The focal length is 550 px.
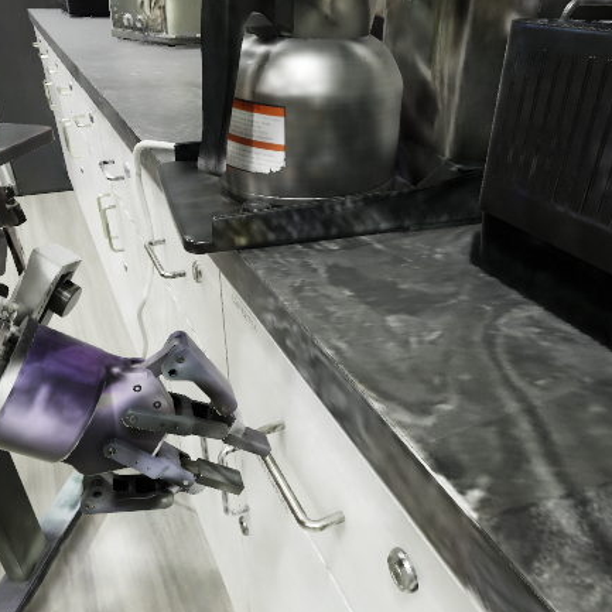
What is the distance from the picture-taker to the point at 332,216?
16.75 inches

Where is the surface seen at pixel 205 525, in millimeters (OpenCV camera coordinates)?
(-194, 425, 1038)

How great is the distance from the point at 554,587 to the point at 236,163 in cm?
37.6

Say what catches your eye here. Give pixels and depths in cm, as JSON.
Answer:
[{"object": "steel coffee carafe", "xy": [277, 110], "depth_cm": 41.8}, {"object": "white power cord", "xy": [151, 143], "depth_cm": 64.6}]

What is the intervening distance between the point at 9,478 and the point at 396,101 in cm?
88.0

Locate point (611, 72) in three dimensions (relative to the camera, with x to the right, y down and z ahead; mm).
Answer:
(147, -111, 269)

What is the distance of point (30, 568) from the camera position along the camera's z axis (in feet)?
3.286

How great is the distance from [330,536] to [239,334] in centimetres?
19.7

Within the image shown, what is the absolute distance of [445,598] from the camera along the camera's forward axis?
0.838 ft

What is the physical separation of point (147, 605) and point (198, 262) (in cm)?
80.3

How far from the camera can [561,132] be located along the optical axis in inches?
11.81

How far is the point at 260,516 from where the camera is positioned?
583 millimetres

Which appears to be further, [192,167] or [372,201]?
[192,167]

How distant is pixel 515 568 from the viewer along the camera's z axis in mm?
188

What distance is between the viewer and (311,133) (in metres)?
0.424

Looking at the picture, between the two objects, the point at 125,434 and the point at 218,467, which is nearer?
the point at 125,434

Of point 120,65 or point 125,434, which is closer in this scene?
point 125,434

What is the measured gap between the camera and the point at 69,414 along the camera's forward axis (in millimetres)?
300
